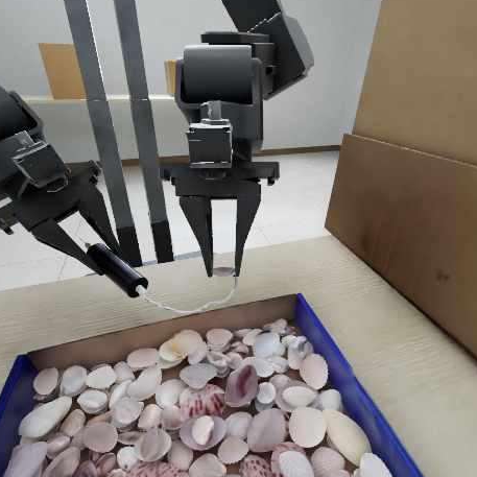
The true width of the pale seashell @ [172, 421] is 0.020 m.
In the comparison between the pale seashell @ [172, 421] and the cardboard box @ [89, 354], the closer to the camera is the pale seashell.
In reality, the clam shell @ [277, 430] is 0.032 m wide.
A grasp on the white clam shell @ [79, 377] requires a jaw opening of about 0.020 m.
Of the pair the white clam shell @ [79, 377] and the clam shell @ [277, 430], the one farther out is the white clam shell.
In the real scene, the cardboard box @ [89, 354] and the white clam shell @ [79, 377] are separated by 0.019 m, point to point.
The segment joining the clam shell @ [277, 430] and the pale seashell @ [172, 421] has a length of 0.083 m.
